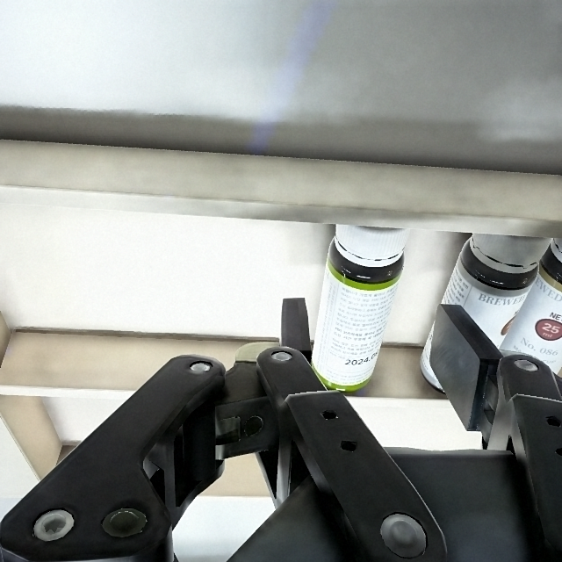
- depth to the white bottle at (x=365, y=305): 0.168 metres
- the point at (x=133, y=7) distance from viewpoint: 0.133 metres
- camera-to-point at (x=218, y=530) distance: 0.364 metres
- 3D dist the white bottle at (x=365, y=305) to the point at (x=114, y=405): 0.143 metres
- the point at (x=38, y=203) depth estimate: 0.141 metres
